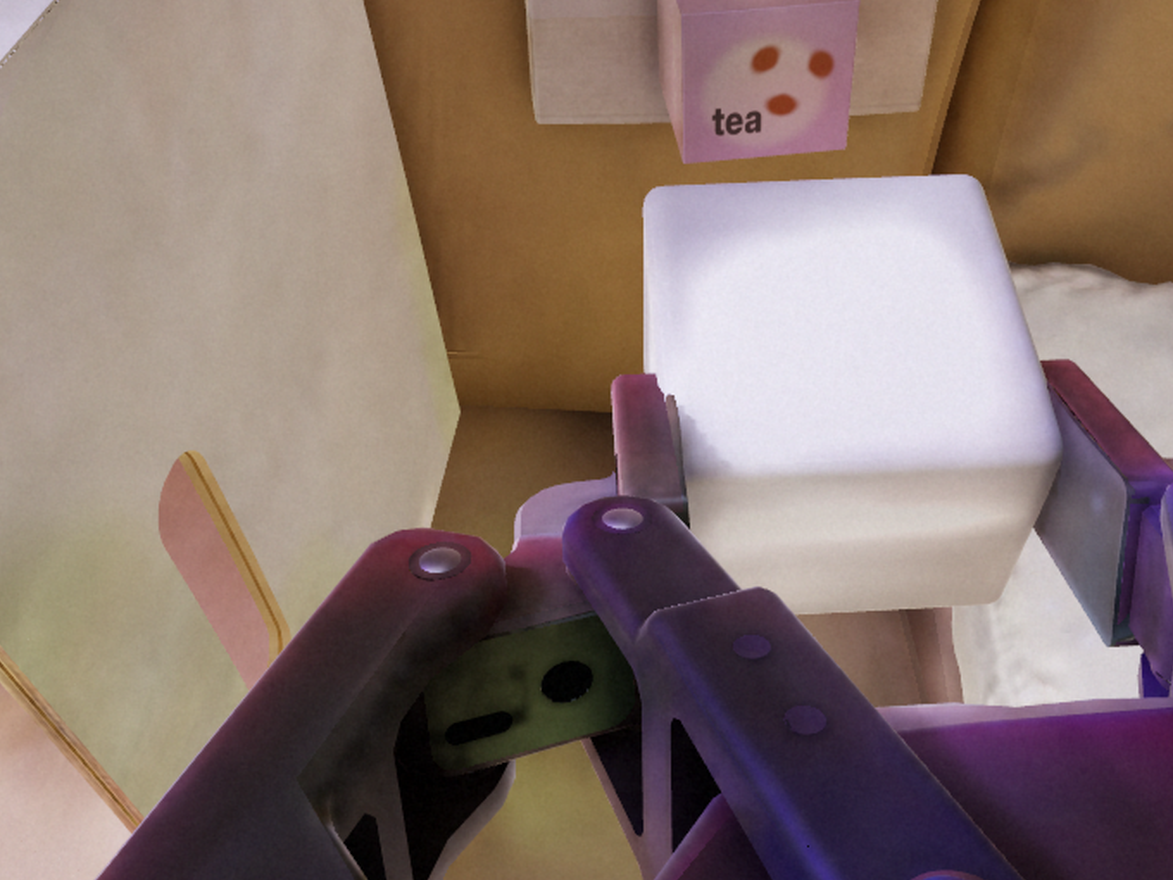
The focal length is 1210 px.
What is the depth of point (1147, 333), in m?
0.508
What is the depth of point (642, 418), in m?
0.150
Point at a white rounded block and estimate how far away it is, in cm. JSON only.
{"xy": [846, 482], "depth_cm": 15.2}
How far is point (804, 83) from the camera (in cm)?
42.4
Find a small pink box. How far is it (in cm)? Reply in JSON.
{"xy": [754, 45], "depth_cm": 41.2}
